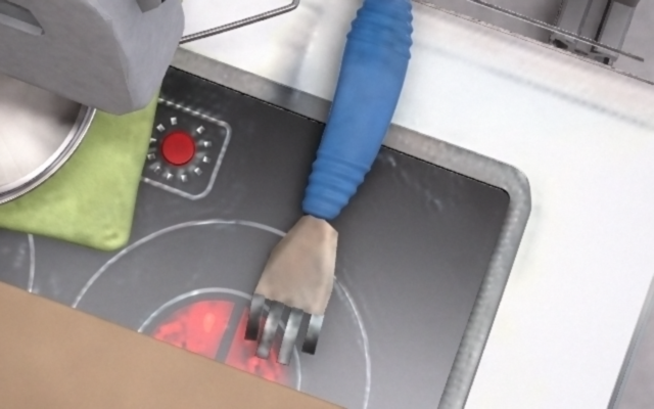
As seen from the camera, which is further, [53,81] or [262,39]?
[262,39]

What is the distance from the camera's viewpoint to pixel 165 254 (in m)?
0.804

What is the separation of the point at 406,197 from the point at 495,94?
4.9 centimetres

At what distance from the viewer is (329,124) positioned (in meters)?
0.800

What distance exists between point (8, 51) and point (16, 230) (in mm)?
132

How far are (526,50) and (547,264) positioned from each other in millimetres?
76

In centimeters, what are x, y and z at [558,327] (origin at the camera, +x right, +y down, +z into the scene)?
(8.0, 4.3, 80.6)

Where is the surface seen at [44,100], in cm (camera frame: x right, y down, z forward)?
(-9.8, -3.6, 80.3)

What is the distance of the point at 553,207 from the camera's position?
0.811 meters

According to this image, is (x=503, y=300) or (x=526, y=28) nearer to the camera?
(x=503, y=300)

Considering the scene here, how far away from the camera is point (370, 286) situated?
80.4 centimetres

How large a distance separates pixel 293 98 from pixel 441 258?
7.6cm

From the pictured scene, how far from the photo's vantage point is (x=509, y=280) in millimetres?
808

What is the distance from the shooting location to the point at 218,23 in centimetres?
81.8

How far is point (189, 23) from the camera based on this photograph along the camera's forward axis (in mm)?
818

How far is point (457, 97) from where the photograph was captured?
0.816 m
